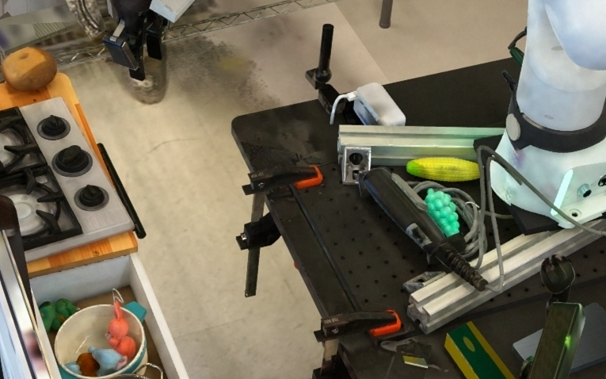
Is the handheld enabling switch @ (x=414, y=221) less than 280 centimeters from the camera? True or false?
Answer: True.
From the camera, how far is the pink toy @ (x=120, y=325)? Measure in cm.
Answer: 205
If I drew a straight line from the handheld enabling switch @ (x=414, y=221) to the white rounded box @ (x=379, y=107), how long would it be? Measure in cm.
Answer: 23
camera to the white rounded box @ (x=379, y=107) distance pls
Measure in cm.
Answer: 207
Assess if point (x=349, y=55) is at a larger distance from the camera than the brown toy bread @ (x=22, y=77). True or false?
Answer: True.
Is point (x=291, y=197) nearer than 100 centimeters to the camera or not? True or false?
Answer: False.
